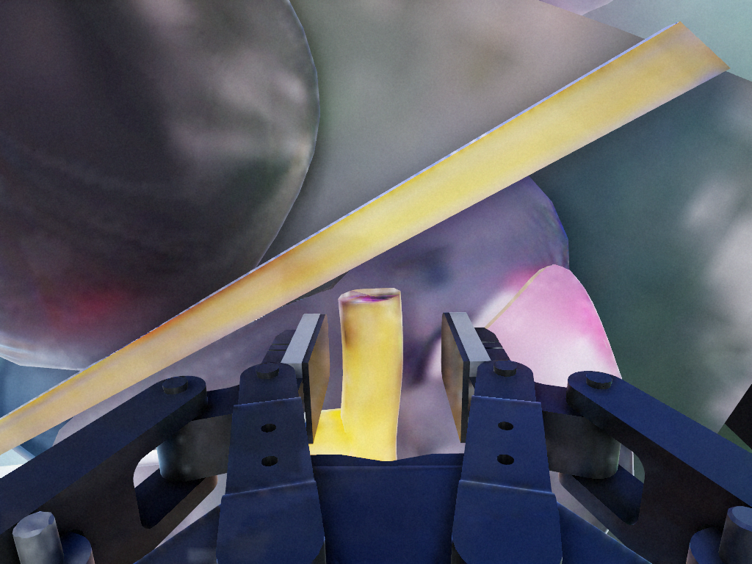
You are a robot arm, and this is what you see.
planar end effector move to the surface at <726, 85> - right 9.9 centimeters, up 7.5 centimeters
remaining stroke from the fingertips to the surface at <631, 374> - 2.2 centimeters
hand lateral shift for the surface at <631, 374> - right 8.6 centimeters
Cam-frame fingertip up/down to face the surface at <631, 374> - down
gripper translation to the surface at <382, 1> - left 0.1 centimeters, up 9.9 centimeters, forward 2.6 centimeters
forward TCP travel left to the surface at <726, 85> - 1.9 centimeters
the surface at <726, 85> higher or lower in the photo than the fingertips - higher
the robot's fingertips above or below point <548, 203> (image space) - below
